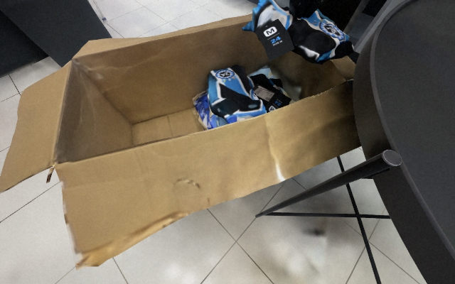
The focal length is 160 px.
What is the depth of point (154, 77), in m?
0.550
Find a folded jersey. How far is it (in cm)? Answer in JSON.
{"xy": [316, 47], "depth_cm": 32.2}
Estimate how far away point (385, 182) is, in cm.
16.6
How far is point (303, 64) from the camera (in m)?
0.489
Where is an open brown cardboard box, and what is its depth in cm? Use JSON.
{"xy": [111, 137], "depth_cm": 49.9}
